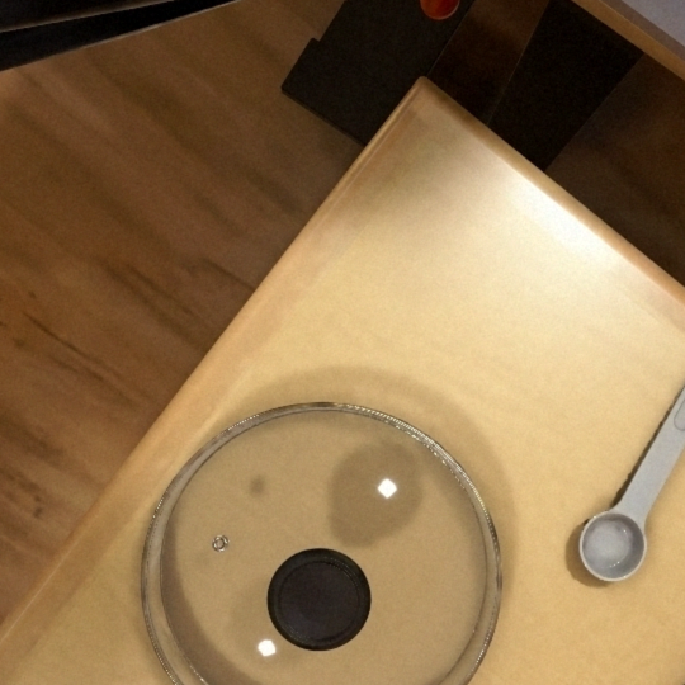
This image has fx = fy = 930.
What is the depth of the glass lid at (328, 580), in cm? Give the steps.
Physical size ≈ 20.5 cm
Edges: (141, 580), (502, 580)
Size in the image = 502 - 141 = 361 px
Depth = focal length × physical size / size in the image = 930 × 20.5 / 361 = 52.8 cm
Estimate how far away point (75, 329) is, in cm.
130.1
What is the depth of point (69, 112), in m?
1.28
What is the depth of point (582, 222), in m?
0.56
